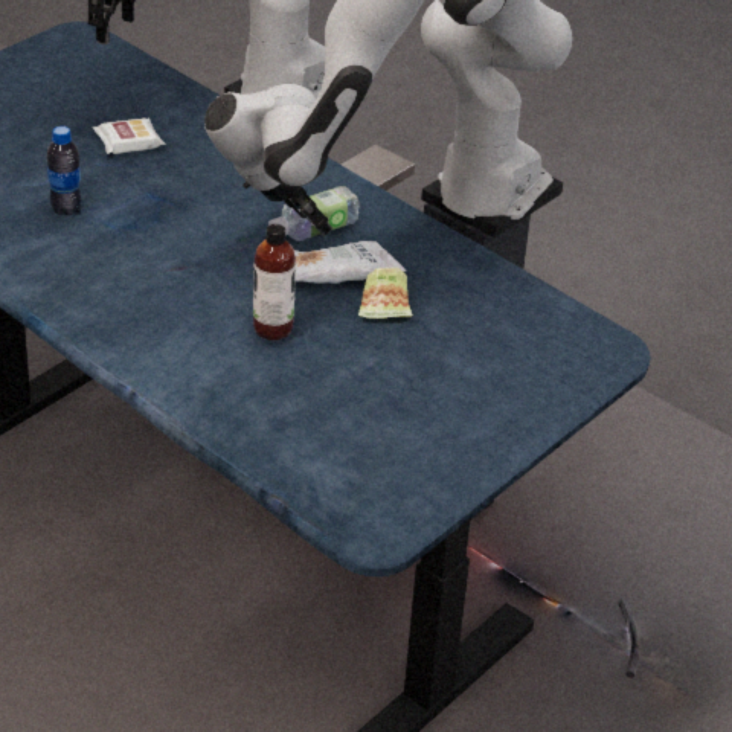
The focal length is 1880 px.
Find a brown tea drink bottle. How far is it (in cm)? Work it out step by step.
Position in the image: (272, 305)
Endpoints: (253, 290), (293, 290)
Size in pixels = 293 - 253 = 40 px
True size ≈ 6.5 cm
Depth = focal length · true size / size in pixels = 1880 · 6.5 / 40 = 305.5 cm
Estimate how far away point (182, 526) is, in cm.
379.5
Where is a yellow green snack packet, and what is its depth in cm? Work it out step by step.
Position in the image: (389, 296)
Endpoints: (381, 268), (385, 316)
Size in pixels = √((385 - 381)² + (316 - 268)²) = 48 px
True size ≈ 8.5 cm
Depth = focal length · true size / size in pixels = 1880 · 8.5 / 48 = 332.9 cm
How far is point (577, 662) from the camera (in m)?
3.57
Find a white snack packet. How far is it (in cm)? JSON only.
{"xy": [112, 134], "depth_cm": 349.0}
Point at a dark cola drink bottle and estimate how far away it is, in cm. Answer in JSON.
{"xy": [69, 156], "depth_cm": 324.8}
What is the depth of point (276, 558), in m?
3.74
